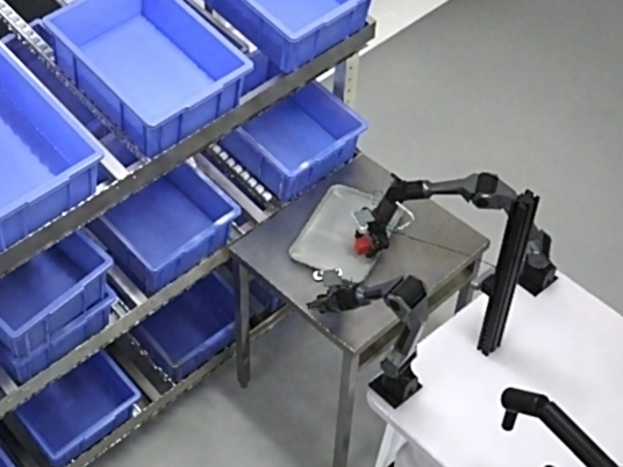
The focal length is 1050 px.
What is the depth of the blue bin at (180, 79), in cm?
294.6
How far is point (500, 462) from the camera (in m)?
2.81
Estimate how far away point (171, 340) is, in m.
3.75
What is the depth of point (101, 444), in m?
3.54
